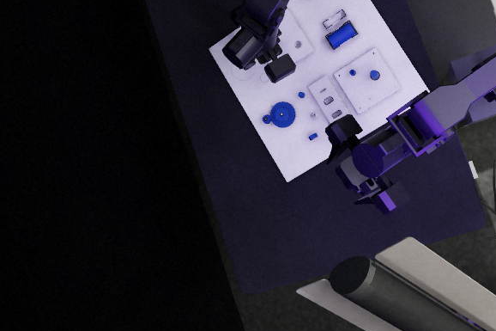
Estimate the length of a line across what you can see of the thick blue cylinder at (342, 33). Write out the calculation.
Physical size: about 6.0 cm
Edges: (330, 42), (353, 27)
Size in the image = sqrt((353 - 330)^2 + (42 - 27)^2) = 27 px
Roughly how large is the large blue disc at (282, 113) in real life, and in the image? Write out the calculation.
Physical size: about 6.1 cm
Edges: (278, 127), (286, 102)
Size in the image = sqrt((286 - 278)^2 + (127 - 102)^2) = 26 px
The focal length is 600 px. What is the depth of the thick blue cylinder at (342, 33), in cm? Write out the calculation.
Distance from the camera = focal length * physical size / size in the image = 600 * 6.0 / 27 = 133.3 cm
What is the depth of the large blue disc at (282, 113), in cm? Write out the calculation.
Distance from the camera = focal length * physical size / size in the image = 600 * 6.1 / 26 = 140.8 cm
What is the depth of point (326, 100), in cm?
139.5
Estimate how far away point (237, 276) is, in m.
1.47
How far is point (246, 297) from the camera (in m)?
2.35
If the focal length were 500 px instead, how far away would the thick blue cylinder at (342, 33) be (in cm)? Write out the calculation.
Distance from the camera = focal length * physical size / size in the image = 500 * 6.0 / 27 = 111.1 cm
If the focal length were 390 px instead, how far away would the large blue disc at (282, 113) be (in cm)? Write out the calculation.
Distance from the camera = focal length * physical size / size in the image = 390 * 6.1 / 26 = 91.5 cm
